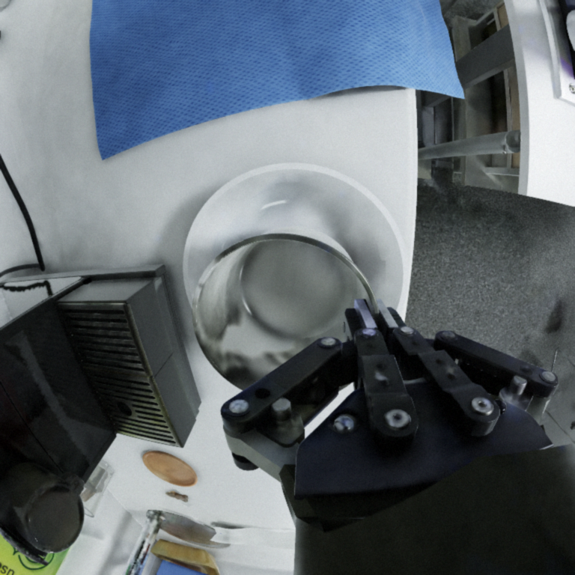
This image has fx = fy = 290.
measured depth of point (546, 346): 1182 mm
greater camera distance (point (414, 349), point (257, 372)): Point (257, 372)
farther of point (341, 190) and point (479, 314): Point (479, 314)
